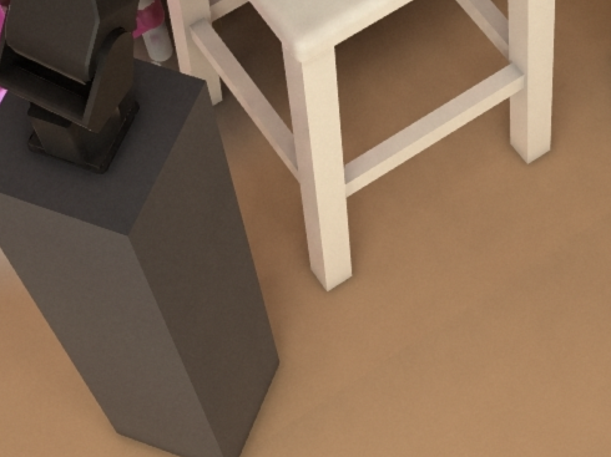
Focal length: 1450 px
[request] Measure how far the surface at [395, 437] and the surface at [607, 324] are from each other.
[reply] 0.28 meters
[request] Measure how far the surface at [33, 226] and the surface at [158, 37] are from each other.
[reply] 0.74 meters
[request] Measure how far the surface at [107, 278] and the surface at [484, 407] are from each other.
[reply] 0.61 meters
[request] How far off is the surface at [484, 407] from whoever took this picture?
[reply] 1.64 meters
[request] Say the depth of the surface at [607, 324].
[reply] 1.67 meters
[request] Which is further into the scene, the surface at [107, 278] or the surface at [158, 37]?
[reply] the surface at [158, 37]
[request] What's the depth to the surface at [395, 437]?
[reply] 1.64 meters
